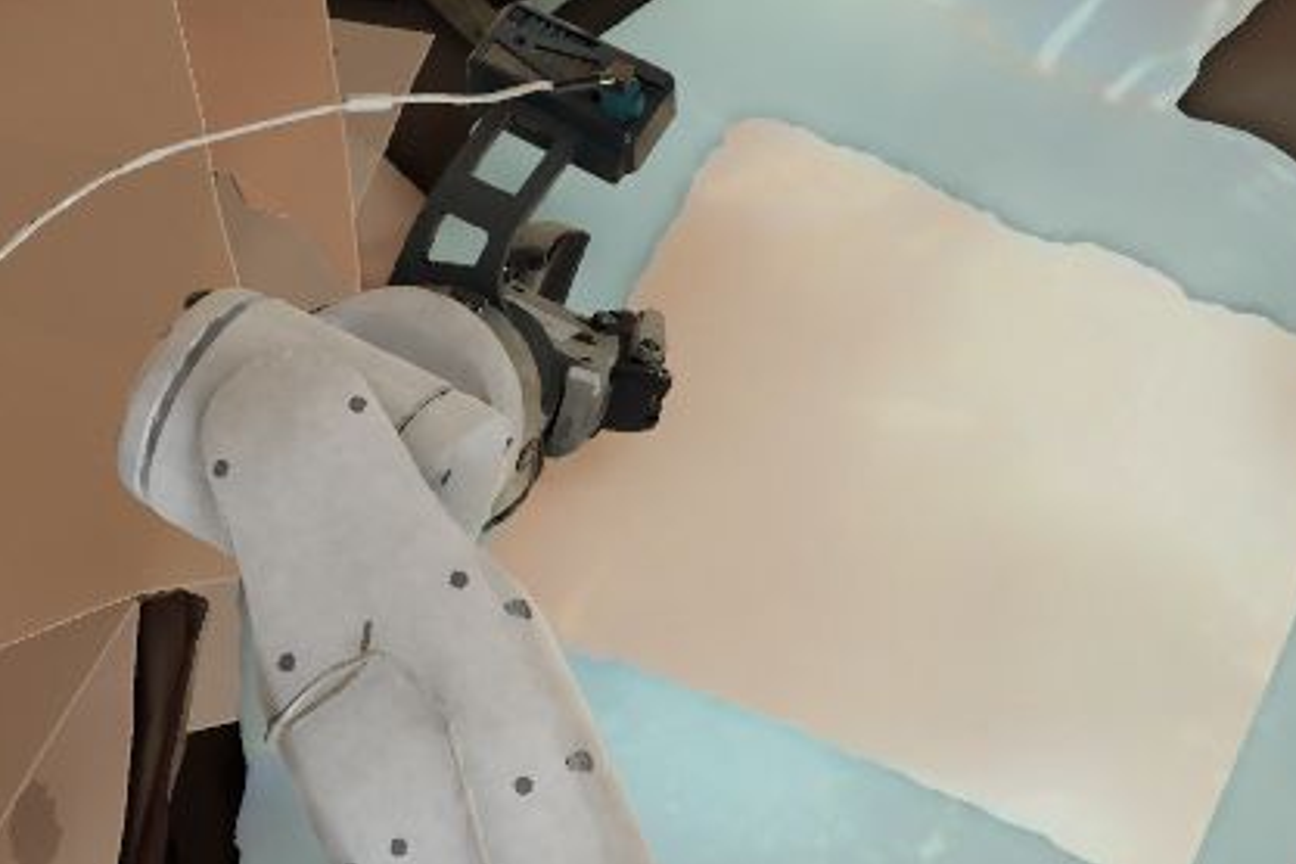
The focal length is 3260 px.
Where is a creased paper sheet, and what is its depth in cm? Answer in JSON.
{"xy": [850, 545], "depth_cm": 124.0}
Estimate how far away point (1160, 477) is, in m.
1.252
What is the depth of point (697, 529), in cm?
124.3
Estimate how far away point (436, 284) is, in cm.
108.0
